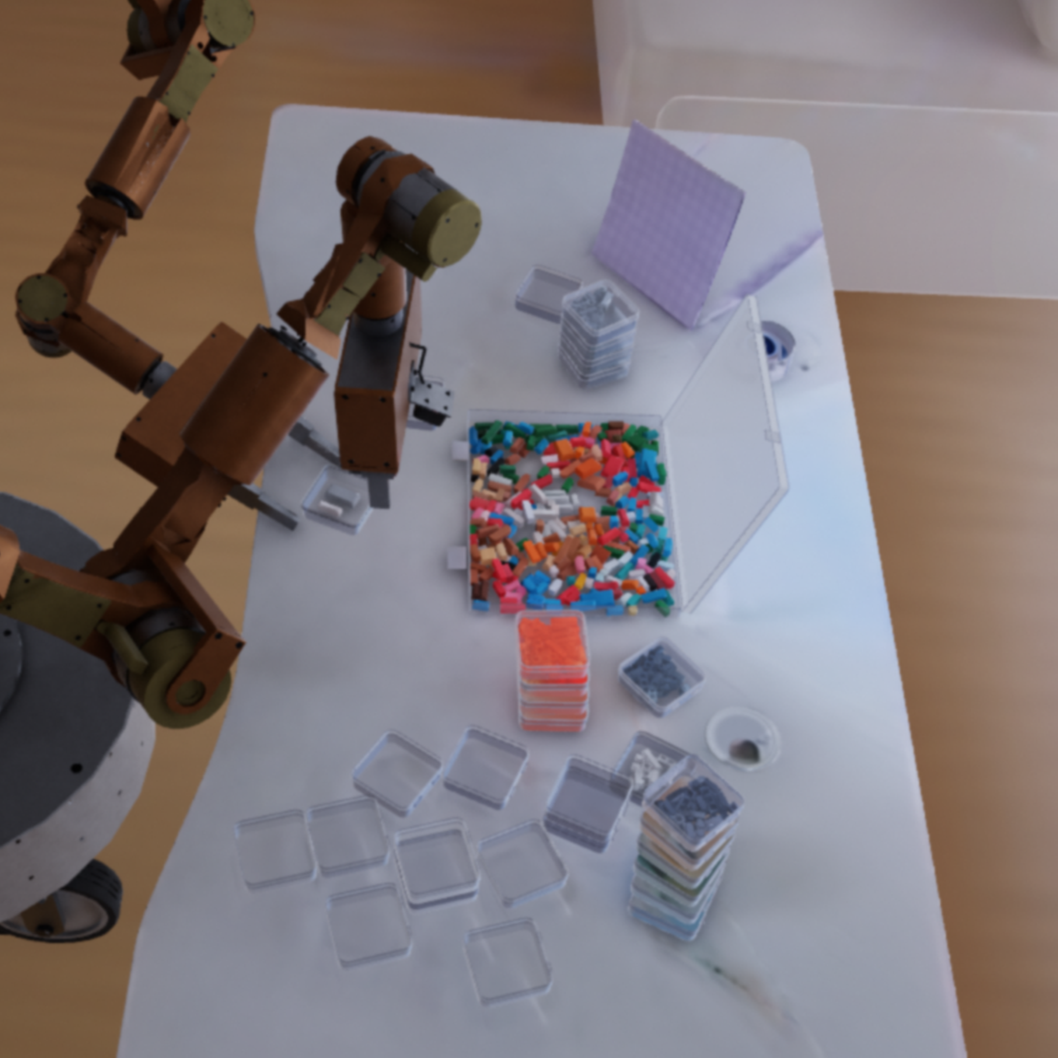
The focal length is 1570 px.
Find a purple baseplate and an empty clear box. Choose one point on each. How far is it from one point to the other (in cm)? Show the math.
Purple baseplate: at (659, 209), depth ≈ 154.1 cm
Empty clear box: at (576, 795), depth ≈ 119.4 cm
Gap in the image plane ≈ 54.6 cm
Depth gap = 154.1 - 119.4 = 34.7 cm
Straight-line distance = sqrt(gap in the image plane^2 + depth gap^2) = sqrt(54.6^2 + 34.7^2) = 64.7 cm
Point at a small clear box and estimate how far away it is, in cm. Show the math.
Location: (657, 680)
Opposite edges: (636, 652), (686, 700)
Span in pixels = sqrt((686 - 636)^2 + (700 - 652)^2) = 69 px
Real span ≈ 5.7 cm
Depth = focal length * real span / span in pixels = 1570 * 5.7 / 69 = 129.7 cm
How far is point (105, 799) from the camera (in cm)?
172.0
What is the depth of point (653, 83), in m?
2.466
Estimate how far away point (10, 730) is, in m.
1.693
